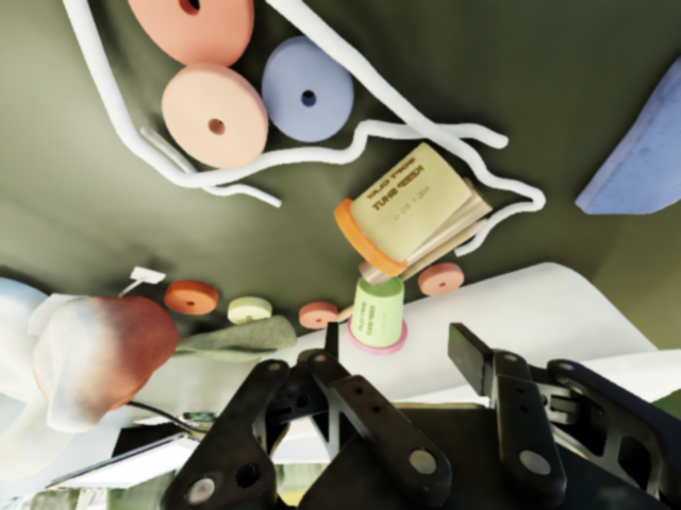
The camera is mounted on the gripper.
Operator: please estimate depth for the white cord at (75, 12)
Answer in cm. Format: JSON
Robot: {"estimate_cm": 8.3}
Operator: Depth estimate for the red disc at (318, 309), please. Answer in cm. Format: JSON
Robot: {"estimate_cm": 24.1}
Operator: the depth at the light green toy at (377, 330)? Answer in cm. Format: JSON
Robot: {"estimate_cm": 20.1}
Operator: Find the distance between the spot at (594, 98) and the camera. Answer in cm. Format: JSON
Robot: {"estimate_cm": 13.0}
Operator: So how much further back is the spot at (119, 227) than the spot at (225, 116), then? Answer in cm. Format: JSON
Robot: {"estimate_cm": 6.1}
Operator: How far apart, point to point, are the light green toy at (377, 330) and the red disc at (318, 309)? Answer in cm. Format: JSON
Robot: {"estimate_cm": 6.3}
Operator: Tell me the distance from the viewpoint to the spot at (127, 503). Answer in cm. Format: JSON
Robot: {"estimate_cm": 131.9}
